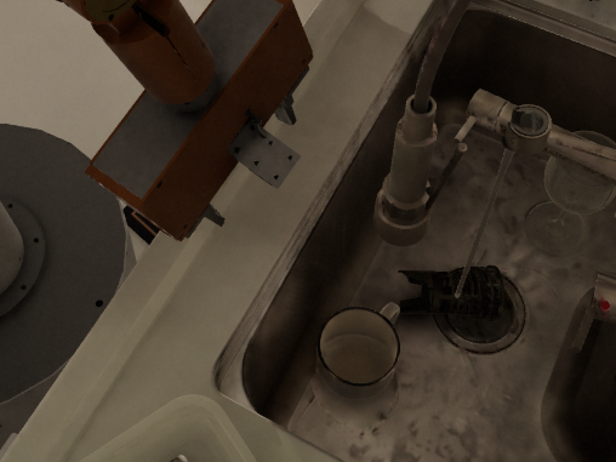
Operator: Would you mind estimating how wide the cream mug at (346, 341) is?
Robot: 0.095 metres.
